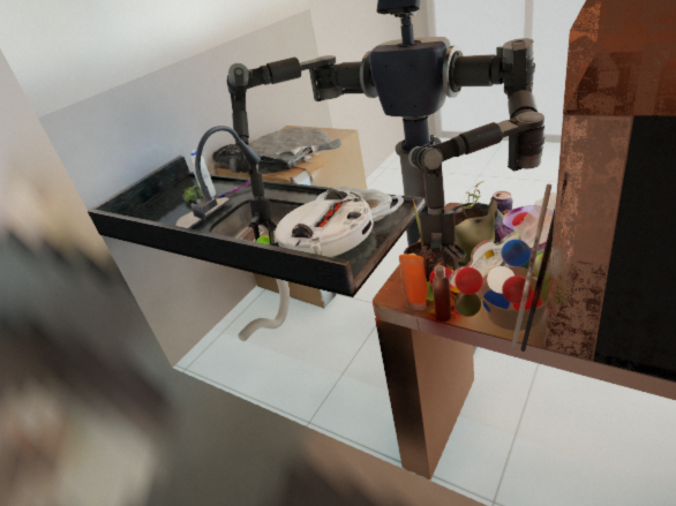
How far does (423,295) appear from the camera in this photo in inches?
52.32

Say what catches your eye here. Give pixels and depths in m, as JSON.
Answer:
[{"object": "black tap", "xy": [197, 208], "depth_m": 1.610}, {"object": "white robot vacuum", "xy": [348, 223], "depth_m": 1.581}, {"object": "orange sunscreen tube", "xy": [417, 287], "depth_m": 1.318}, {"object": "brown bottle", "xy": [440, 296], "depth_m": 1.259}, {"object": "black plastic sack", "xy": [268, 166], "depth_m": 2.385}]

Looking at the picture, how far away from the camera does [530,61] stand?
4.991ft

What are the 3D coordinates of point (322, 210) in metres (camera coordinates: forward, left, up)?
(1.713, 0.056, 0.154)

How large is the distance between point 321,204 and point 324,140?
35.94 inches

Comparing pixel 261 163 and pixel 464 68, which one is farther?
pixel 261 163

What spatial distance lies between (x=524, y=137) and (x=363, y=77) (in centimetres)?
73.2

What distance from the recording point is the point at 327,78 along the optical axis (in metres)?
1.93

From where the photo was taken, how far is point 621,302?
1.00 metres

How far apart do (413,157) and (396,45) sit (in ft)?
2.25

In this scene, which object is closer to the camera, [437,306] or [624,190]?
[624,190]

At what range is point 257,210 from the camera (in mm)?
1922

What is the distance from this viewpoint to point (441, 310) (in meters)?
1.29

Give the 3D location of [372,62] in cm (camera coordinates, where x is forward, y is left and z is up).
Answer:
(174.6, -12.5, 70.1)

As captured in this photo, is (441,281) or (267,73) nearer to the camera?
(441,281)

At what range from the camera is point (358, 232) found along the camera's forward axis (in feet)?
5.17

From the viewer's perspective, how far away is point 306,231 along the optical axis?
1576mm

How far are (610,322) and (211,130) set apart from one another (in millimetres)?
1276
